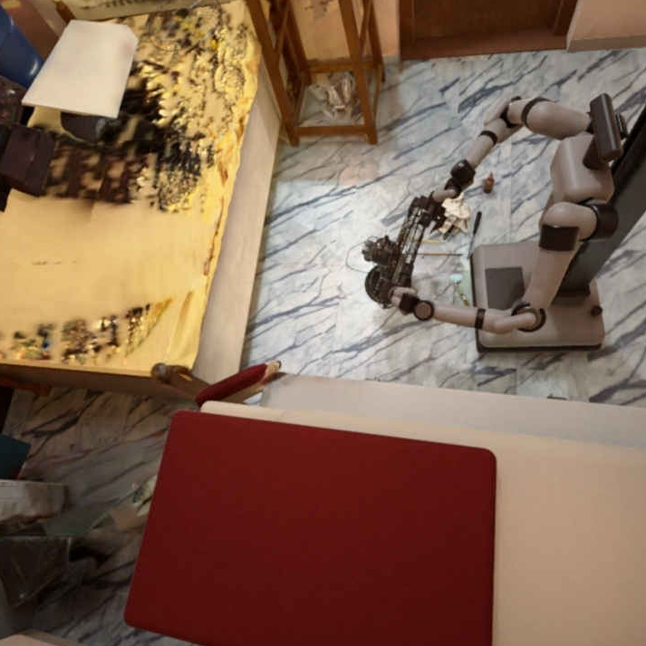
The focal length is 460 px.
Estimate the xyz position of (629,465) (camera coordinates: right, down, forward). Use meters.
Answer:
(0.704, 0.328, 1.059)

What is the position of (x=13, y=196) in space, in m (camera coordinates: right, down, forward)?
(-1.415, -0.578, 2.074)

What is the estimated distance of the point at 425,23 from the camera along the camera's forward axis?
269.1 cm

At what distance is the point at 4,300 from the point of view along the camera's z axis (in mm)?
1868

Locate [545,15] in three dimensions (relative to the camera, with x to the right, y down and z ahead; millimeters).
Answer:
(1221, -1682, 2556)

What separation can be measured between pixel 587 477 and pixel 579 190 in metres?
0.712

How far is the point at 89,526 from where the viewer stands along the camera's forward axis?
182.0 centimetres

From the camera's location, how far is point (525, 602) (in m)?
1.004

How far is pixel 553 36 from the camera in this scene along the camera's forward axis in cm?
258.6

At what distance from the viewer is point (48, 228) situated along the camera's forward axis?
1959 mm

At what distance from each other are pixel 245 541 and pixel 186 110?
179.8 centimetres

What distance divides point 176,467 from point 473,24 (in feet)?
9.301

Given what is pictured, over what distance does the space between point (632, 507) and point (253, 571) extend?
880mm

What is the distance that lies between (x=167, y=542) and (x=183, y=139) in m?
1.603

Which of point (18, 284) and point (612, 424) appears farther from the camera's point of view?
point (18, 284)

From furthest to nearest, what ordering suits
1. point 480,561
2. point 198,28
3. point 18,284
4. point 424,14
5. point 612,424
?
point 424,14 > point 198,28 > point 18,284 > point 612,424 > point 480,561

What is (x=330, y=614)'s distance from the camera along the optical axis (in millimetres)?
1021

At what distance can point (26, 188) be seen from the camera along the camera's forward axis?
201.5 cm

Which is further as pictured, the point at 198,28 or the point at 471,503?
the point at 198,28

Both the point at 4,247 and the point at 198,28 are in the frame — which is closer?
the point at 4,247

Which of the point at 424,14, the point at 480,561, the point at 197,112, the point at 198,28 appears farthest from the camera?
the point at 424,14

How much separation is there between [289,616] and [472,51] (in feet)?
9.569

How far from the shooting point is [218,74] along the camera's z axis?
2.090m
